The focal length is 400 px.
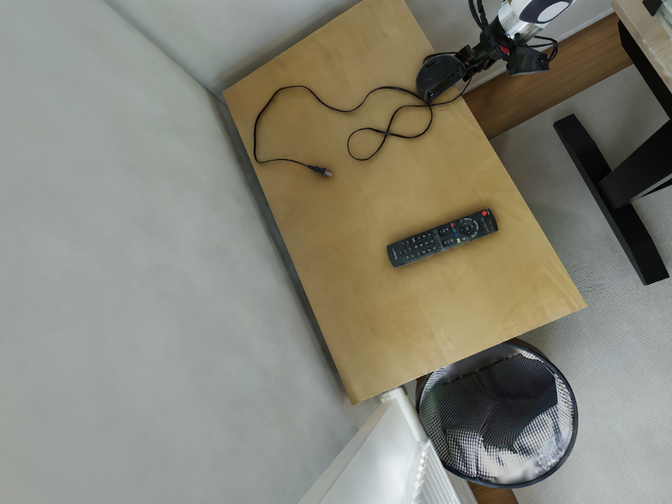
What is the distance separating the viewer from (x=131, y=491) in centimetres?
33.1

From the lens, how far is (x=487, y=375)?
1045 millimetres

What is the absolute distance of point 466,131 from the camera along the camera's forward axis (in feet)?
2.674

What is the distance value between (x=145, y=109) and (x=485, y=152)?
639 mm

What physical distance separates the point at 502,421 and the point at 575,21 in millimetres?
1412

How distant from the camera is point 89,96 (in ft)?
1.840

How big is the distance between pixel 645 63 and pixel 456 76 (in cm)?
40.1

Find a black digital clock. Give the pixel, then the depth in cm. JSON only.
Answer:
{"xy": [447, 71], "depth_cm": 80.0}

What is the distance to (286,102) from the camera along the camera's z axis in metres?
0.949

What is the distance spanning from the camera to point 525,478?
40.18 inches

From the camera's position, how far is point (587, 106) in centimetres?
146.0

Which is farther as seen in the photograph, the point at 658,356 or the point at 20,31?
the point at 658,356

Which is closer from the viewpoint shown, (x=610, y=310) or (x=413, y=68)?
(x=413, y=68)

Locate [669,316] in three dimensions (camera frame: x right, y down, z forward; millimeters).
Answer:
(1084, 210, 1304)

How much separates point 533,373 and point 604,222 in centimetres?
70.8

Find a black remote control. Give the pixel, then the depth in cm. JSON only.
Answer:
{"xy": [470, 228], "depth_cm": 76.3}

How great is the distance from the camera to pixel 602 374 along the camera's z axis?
133.8 cm

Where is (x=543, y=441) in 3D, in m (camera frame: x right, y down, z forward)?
(0.528, 0.483, 1.019)

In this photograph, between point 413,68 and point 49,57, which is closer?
point 49,57
